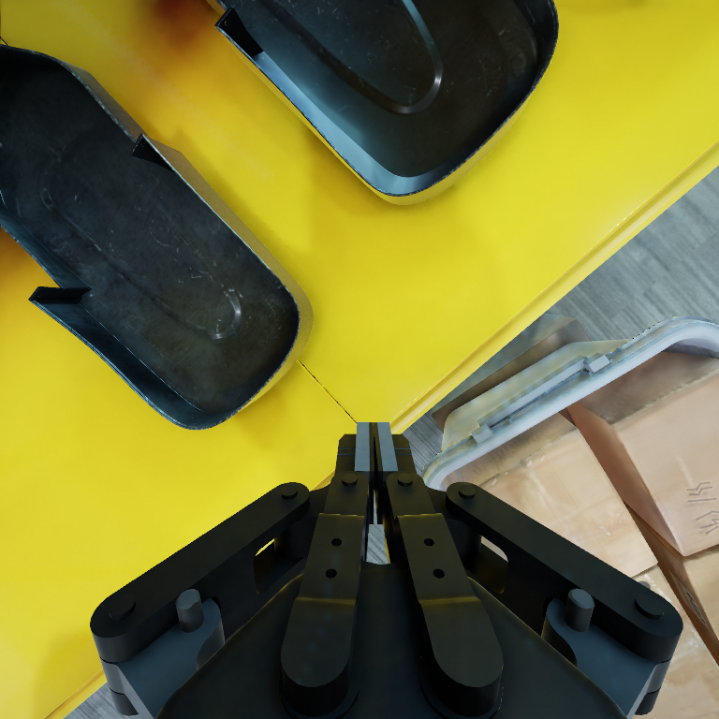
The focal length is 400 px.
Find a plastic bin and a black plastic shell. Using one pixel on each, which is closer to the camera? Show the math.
Plastic bin: at (474, 424), depth ≈ 69.6 cm
Black plastic shell: at (81, 160), depth ≈ 30.1 cm
Compare the depths: 30.1 < 69.6
Answer: black plastic shell
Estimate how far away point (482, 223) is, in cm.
28.2
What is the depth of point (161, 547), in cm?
35.8
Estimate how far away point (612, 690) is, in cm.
7.8
